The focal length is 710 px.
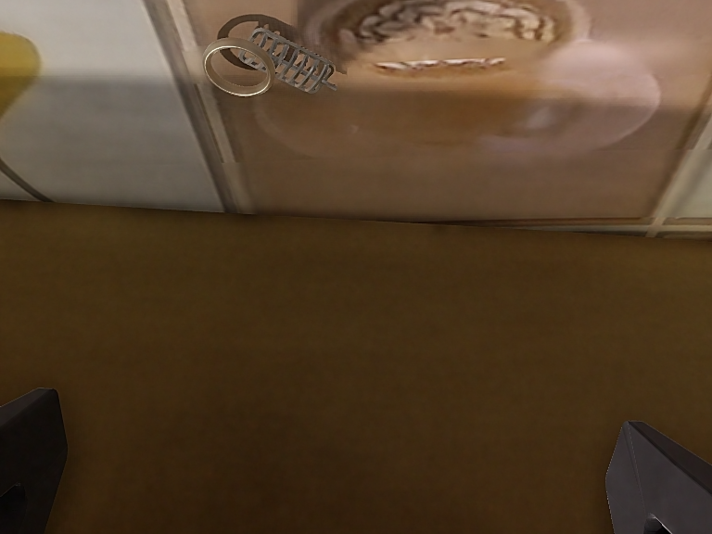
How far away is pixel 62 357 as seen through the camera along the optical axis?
149 millimetres

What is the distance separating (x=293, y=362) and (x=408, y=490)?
3.6cm

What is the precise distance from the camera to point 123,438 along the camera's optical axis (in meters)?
0.140

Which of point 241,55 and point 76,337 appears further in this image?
point 76,337

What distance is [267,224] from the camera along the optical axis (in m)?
0.171

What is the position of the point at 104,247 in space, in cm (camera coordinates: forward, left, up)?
(16.4, 5.9, 0.4)

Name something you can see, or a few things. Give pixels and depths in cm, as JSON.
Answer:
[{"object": "silver hair clip", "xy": [316, 84], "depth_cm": 13.0}, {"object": "small gold ring", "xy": [253, 54], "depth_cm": 12.1}]

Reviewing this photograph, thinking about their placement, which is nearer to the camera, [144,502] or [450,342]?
[144,502]

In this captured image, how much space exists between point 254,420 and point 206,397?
0.45 inches

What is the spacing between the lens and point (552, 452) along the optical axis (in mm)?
146

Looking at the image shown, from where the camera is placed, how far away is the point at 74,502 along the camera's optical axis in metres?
0.133

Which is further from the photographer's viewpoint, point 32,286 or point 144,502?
point 32,286

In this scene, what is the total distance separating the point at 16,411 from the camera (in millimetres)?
98

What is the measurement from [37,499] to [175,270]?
0.220ft

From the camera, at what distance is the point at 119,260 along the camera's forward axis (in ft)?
0.534

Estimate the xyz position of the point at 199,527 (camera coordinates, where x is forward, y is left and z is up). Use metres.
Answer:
(0.132, 0.029, -0.049)

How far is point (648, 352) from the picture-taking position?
0.161 m

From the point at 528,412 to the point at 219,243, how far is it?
0.080 m
